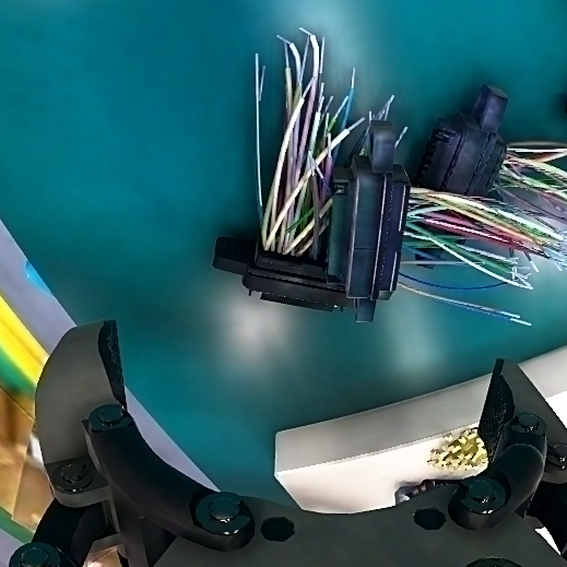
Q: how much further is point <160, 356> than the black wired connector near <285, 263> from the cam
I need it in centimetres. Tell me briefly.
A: Close to 8.3 centimetres.
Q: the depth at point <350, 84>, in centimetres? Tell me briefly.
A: Maybe 20.6 centimetres.
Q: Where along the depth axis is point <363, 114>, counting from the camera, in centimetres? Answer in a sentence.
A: The depth is 21.5 centimetres.
